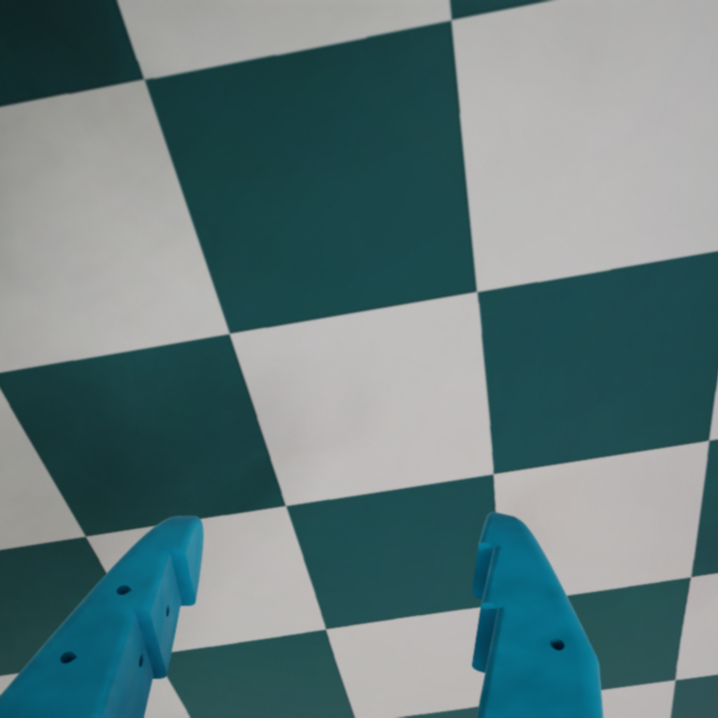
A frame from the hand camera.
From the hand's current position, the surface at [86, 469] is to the left.
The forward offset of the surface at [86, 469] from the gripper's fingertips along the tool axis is 7 cm.
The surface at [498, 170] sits 8 cm from the gripper's fingertips.
